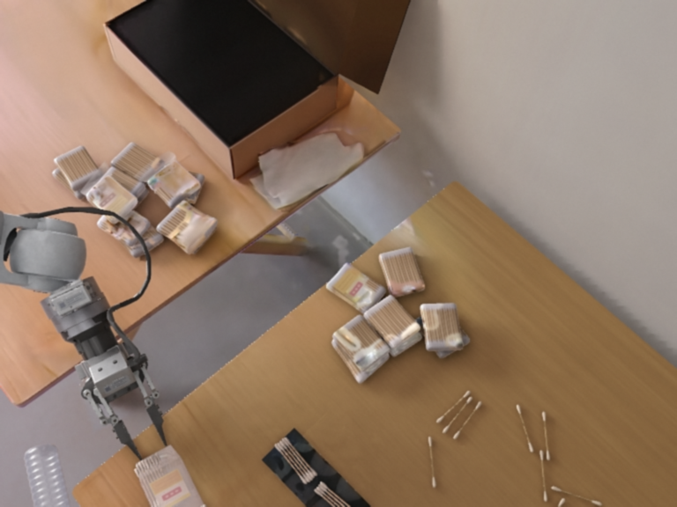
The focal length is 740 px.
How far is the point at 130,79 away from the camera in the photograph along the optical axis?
1.338 m

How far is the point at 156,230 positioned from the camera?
1170 mm

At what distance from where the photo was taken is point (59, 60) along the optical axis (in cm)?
135.2

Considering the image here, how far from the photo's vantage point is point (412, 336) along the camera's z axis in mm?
1098

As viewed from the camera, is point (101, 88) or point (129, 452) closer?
point (129, 452)

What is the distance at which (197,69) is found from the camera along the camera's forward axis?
4.090ft

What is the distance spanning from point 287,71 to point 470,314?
0.505 meters

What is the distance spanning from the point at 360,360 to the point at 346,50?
19.80 inches

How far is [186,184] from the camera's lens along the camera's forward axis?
1.194 metres

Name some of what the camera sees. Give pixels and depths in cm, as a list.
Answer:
- black rectangular sheet (301,446): 102.5 cm
- white crumpled paper (280,183): 122.6 cm
- filled bag (183,216): 116.4 cm

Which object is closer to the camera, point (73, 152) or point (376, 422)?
point (376, 422)

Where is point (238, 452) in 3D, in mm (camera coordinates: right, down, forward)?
(-137, 273, 1019)

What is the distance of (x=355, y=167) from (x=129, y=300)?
44.6 centimetres

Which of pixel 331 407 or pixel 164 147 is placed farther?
pixel 164 147

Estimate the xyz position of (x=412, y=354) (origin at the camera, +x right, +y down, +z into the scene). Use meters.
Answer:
(0.110, 0.149, 1.102)

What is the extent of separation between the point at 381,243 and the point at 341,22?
35.8 centimetres

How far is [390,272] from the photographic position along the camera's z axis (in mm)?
1150

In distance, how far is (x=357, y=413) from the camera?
1.054 metres
